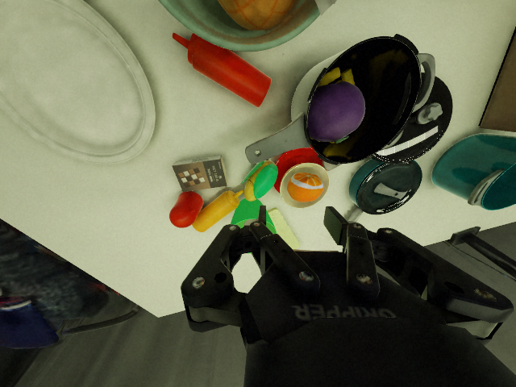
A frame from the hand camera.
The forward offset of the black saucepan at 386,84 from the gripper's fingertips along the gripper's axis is 2.6 inches.
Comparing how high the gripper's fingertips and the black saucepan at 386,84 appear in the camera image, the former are lower.
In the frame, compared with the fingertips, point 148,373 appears lower.
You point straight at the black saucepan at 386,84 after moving 4.2 inches to the right and 5.3 inches up.
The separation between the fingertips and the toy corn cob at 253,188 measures 3.5 inches.
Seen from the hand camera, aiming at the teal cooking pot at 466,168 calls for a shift up.
